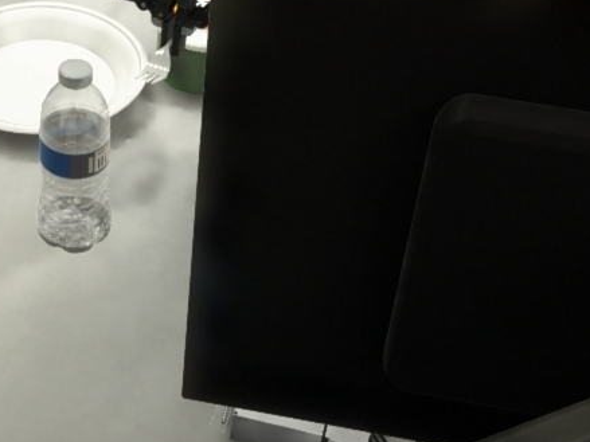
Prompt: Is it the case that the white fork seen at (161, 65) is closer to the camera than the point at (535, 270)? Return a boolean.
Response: False

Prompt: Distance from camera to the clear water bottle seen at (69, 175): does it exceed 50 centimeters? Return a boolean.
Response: True

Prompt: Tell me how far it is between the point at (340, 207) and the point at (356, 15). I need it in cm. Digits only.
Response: 13.2

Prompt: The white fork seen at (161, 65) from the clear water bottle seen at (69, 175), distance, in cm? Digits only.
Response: 17.4

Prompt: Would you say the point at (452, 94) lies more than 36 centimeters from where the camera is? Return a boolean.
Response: True

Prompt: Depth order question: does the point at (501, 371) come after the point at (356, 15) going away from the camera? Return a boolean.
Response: True

